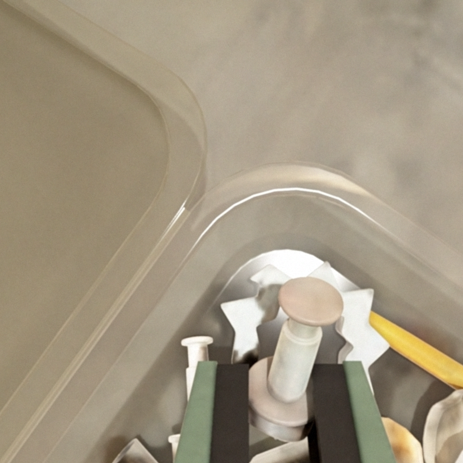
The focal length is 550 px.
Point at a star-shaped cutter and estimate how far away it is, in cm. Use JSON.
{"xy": [244, 313], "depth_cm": 16.9}
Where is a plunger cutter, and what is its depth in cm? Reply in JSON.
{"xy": [301, 334], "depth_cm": 11.5}
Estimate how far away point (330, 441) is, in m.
0.112
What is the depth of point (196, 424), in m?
0.114
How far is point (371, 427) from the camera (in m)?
0.114
